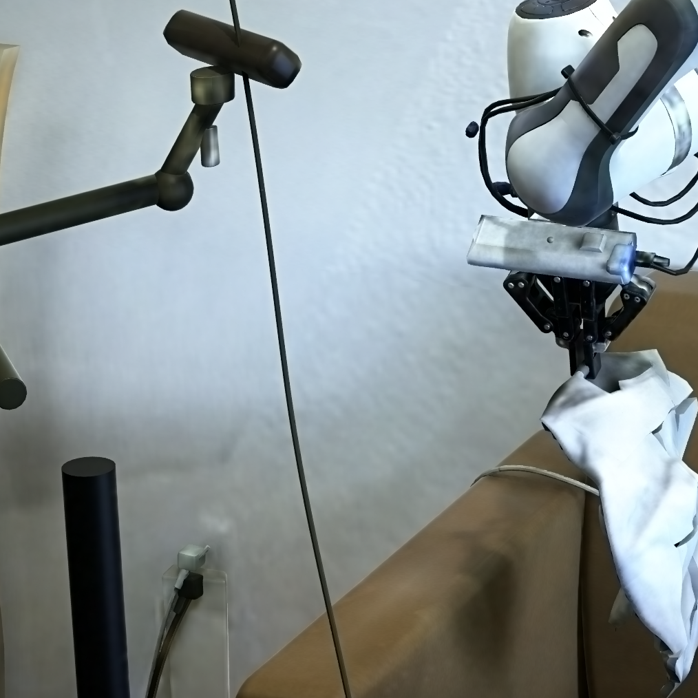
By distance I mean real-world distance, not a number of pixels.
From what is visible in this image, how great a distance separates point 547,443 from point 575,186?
2.675 ft

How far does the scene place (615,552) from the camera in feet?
9.563

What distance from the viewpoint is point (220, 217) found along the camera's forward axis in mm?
3686

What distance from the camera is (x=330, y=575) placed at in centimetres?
377.0

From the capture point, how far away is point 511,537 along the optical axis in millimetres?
3240

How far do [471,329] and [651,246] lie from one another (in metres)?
0.225

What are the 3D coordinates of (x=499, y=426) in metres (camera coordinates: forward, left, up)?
(3.623, -0.155, -0.080)

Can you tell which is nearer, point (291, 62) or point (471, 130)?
point (291, 62)

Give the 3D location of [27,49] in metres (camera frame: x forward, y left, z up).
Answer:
(3.722, 0.340, 0.317)

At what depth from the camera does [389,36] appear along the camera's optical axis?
3534mm

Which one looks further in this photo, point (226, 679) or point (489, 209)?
point (226, 679)

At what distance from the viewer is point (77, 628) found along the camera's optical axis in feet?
6.789

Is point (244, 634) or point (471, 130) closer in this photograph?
point (471, 130)

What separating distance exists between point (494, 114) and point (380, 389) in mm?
953

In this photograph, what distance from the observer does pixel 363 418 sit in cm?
369.0

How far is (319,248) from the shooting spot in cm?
364.7

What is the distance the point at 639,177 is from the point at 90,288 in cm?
117.6
